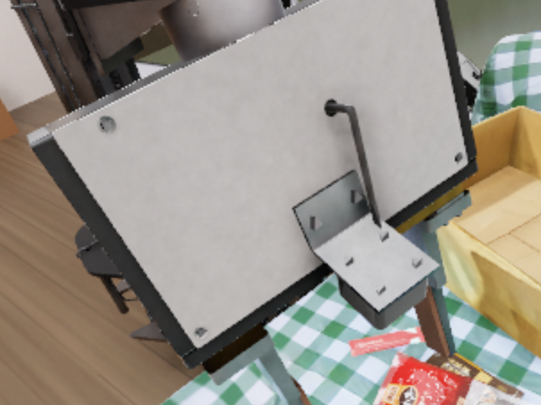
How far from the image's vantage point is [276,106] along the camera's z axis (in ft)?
0.513

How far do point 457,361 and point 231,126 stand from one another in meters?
0.484

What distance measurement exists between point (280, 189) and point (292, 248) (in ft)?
0.070

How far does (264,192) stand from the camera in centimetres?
15.9

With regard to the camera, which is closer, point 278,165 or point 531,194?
point 278,165

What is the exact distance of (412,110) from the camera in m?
0.179

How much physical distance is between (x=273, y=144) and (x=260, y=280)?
0.045 meters

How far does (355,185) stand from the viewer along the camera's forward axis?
0.562ft

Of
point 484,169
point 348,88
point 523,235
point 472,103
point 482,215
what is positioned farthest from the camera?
point 472,103

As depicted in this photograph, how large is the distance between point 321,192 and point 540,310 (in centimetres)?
43.0

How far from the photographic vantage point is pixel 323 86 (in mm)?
162

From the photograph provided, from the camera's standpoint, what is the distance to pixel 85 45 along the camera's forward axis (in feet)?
2.980

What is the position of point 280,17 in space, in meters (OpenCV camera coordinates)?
(0.004, -0.055, 0.160)

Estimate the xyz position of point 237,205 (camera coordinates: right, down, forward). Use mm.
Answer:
(-10, 2, 156)

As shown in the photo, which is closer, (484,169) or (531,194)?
(531,194)

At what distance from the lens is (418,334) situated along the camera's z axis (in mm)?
586

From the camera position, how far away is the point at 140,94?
0.139 m

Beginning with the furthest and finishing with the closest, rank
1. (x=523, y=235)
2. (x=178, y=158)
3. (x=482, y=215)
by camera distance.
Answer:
1. (x=482, y=215)
2. (x=523, y=235)
3. (x=178, y=158)

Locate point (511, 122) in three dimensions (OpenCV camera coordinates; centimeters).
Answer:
(38.3, -12.2, 76.1)

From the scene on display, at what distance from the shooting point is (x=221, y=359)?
0.170 m

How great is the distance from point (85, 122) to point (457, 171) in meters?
0.137

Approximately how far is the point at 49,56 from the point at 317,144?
37.59 inches
